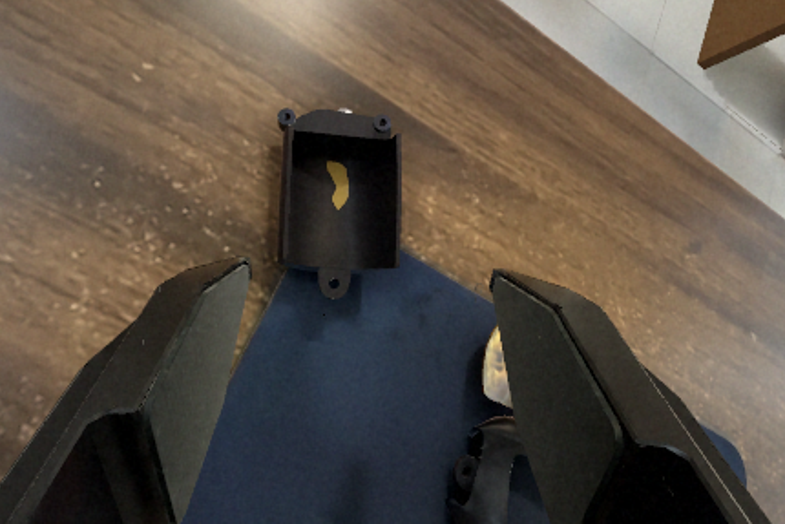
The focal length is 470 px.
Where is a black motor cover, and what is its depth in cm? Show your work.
Location: (322, 220)
Endpoints: (339, 110), (339, 297)
Size in pixels = 297 - 110 = 187 px
Real size ≈ 5.9 cm
Depth = focal length × real size / size in pixels = 470 × 5.9 / 187 = 14.8 cm
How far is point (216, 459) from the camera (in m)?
0.136
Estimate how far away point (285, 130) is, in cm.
14.7
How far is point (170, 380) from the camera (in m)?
0.064
